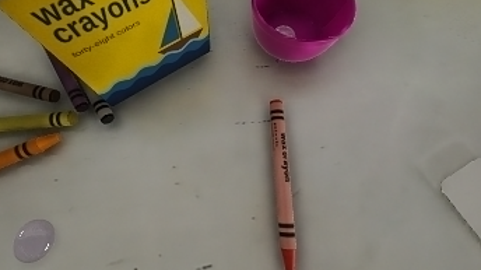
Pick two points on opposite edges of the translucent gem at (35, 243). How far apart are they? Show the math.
Physical size ≈ 1.9 cm
Edge pixels: (20, 228), (46, 254)
Size in the image = √((46 − 20)² + (254 − 228)²) = 37 px
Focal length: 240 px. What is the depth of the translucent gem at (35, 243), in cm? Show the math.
Depth = focal length × physical size ÷ size in the image = 240 × 1.9 ÷ 37 = 12.3 cm
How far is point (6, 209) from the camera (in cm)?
13.0
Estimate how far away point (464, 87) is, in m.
0.155
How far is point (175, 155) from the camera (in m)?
0.140
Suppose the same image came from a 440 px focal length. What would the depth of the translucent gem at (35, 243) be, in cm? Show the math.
Depth = focal length × physical size ÷ size in the image = 440 × 1.9 ÷ 37 = 22.6 cm
